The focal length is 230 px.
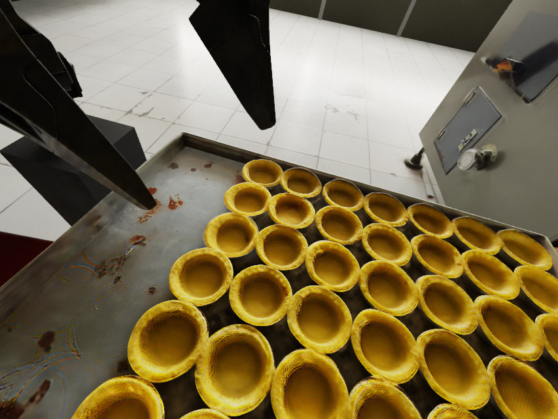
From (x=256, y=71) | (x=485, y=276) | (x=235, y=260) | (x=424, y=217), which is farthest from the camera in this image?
(x=424, y=217)

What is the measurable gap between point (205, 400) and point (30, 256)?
1.175ft

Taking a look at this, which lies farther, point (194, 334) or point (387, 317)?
point (387, 317)

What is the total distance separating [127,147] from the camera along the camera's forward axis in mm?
427

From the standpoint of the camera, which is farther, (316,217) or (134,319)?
(316,217)

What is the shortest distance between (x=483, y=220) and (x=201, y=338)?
420 millimetres

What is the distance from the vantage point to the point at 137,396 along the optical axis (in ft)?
0.576

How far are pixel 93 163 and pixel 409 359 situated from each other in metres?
0.279

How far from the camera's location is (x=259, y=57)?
0.379 feet

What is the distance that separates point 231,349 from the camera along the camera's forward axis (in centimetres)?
21.1

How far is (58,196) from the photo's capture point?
412 mm

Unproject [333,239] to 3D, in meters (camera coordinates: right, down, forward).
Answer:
(0.067, 0.037, 0.294)

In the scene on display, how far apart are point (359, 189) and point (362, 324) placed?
0.693 ft

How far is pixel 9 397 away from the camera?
0.168m

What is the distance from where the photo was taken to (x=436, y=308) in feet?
0.897

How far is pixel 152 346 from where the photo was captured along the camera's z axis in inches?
7.95

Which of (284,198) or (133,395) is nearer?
(133,395)

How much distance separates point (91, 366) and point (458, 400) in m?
0.309

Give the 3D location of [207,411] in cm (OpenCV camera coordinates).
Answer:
(-5.4, 14.9, 16.9)

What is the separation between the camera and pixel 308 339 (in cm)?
22.5

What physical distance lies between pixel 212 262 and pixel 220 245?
2.7 centimetres

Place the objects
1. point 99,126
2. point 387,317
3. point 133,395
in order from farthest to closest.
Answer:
point 99,126 > point 387,317 > point 133,395

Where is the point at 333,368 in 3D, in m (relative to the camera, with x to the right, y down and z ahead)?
(0.046, 0.136, 0.202)
